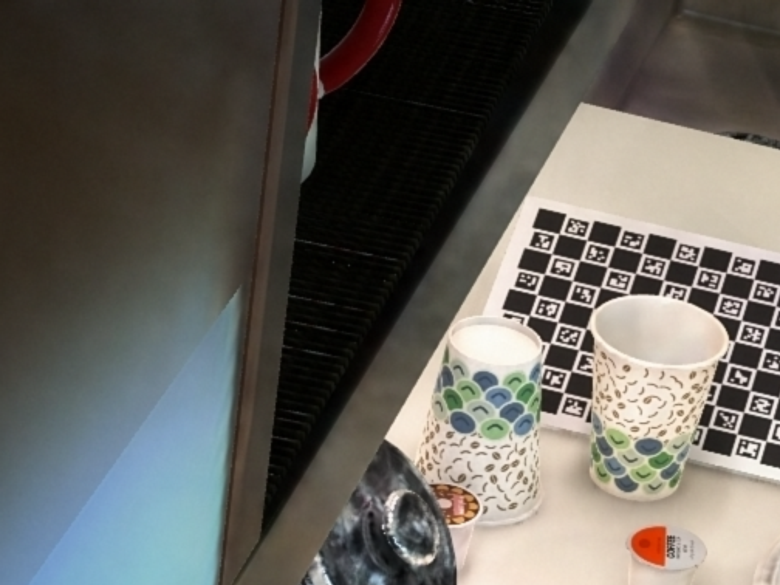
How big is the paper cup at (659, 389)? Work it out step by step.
True span ≈ 13.1 cm
Opposite edges: (659, 295), (659, 497)
Apparent span = 497 - 295 = 202 px
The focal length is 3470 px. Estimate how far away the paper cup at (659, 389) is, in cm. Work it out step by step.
Distance = focal length * true span / apparent span = 3470 * 13.1 / 202 = 225.0 cm
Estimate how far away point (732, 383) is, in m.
2.335
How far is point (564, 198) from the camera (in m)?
2.579
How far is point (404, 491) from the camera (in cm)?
189.6
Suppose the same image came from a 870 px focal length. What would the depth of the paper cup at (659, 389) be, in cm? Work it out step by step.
Distance = focal length * true span / apparent span = 870 * 13.1 / 202 = 56.4 cm
